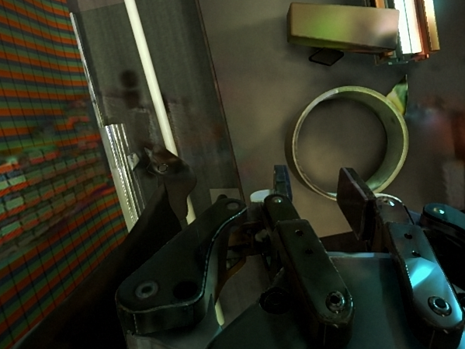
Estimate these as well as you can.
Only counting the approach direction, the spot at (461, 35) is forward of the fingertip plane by eighty-four millimetres.
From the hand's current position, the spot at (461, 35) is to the right.
